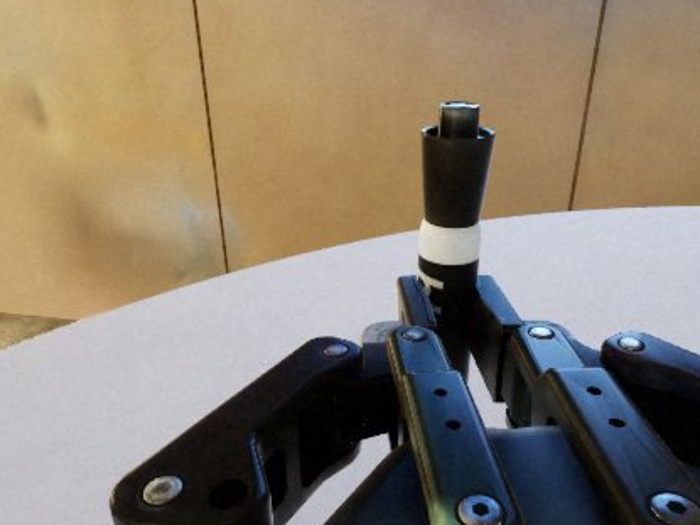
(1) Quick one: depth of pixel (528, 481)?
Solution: 0.08 metres
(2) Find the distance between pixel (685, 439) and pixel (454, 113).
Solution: 0.09 metres
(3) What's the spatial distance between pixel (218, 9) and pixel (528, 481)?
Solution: 1.41 metres
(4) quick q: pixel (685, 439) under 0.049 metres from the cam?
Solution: nope
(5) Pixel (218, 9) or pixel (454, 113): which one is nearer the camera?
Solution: pixel (454, 113)
